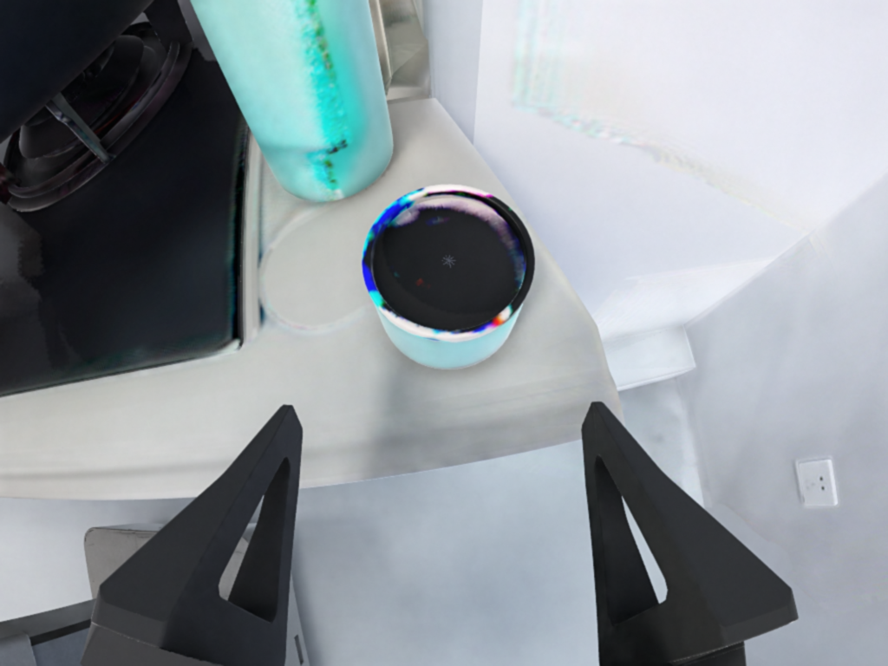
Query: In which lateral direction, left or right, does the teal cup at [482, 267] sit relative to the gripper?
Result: Right.
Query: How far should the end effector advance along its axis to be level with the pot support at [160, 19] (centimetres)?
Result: 26.1 centimetres.
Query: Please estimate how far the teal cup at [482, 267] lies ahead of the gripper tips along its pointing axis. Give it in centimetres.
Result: 5.9 centimetres.
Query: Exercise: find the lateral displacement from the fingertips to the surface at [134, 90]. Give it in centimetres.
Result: Left by 24.1 centimetres.
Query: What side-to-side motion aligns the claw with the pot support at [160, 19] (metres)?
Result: Left by 0.217 metres.
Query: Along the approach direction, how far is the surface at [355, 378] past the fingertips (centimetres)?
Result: 5.3 centimetres.
